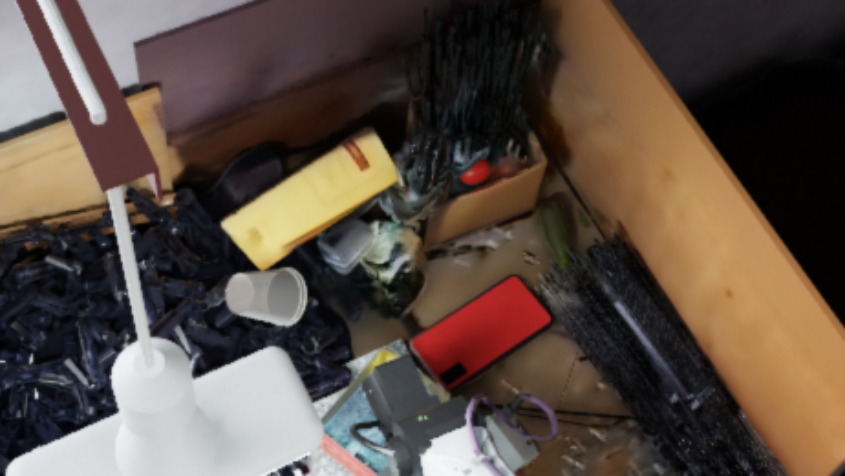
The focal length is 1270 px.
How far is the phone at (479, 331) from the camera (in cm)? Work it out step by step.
Real size ≈ 8.1 cm
Endpoints: (462, 305), (500, 362)
Size in the image = √((500 − 462)² + (362 − 305)²) = 69 px
Depth = focal length × real size / size in the image = 1270 × 8.1 / 69 = 149.1 cm
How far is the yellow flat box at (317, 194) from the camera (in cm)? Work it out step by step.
Real size ≈ 20.2 cm
Endpoints: (239, 247), (385, 149)
Size in the image = √((385 − 239)² + (247 − 149)²) = 176 px
Depth = focal length × real size / size in the image = 1270 × 20.2 / 176 = 145.8 cm
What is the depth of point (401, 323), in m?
1.514
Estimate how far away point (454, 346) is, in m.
1.486
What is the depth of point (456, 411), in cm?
112.1
